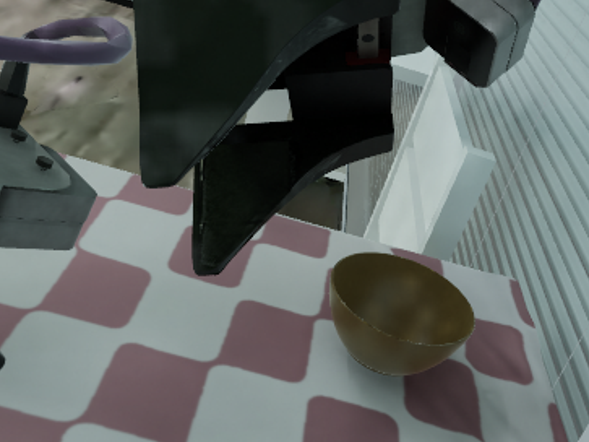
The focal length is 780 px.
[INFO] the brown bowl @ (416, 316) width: 4.6 in
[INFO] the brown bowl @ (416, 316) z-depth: 25.9 in
